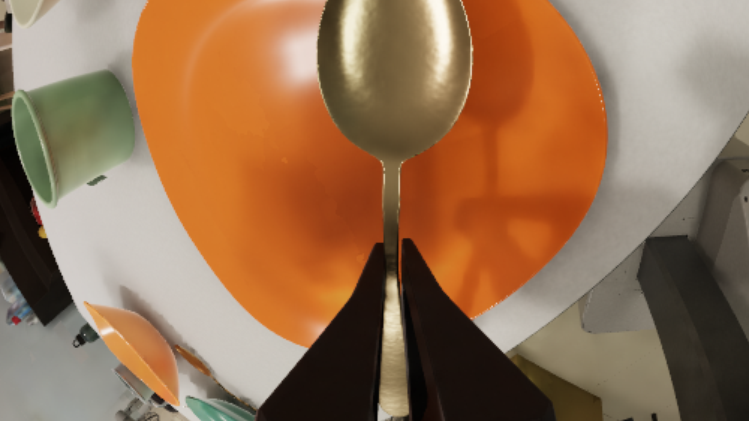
Question: How far does the hand need to go straight ahead to be even with the orange bowl at column 129, row 331?
Answer: 6.2 cm

Question: How far ahead along the tool axis is the green mug at column 62, row 147 from the TCP?
Answer: 4.8 cm

Question: Looking at the gripper, is the orange bowl at column 129, row 331 off to its left or its right?
Answer: Left

Question: hmm, the green mug at column 62, row 147... left of my hand or right?
Answer: Left

